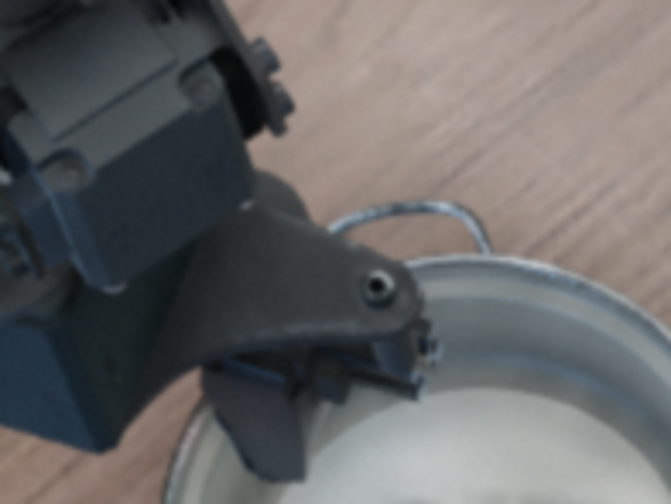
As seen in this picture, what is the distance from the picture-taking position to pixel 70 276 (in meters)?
0.754

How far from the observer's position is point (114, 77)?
0.725m

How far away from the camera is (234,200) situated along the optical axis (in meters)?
0.748

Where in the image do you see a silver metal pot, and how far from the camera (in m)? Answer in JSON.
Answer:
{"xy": [590, 461], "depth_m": 0.903}

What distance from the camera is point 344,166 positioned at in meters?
0.936

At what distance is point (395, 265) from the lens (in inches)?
31.32

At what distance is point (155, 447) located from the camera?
36.07 inches

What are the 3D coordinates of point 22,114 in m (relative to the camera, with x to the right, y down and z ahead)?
(-0.043, -0.019, 0.725)

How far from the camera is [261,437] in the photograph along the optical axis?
2.733 ft

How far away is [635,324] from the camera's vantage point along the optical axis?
88.2 centimetres

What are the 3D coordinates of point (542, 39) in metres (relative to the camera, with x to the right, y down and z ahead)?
(0.037, -0.038, 0.943)
